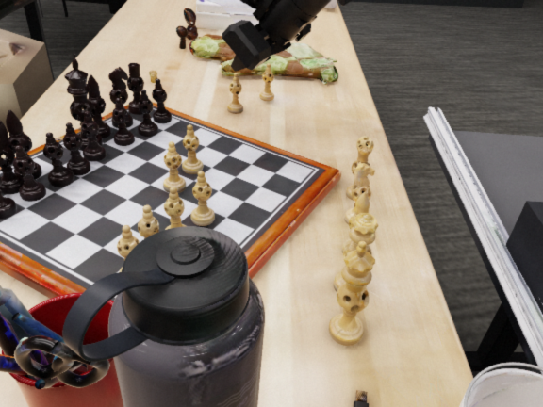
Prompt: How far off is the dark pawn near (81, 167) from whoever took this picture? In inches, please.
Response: 25.3

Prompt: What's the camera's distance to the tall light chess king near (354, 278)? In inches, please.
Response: 16.9

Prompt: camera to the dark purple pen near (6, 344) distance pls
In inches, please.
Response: 13.2

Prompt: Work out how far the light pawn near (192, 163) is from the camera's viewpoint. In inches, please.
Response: 26.0

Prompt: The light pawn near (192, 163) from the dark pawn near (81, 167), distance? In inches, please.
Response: 5.5

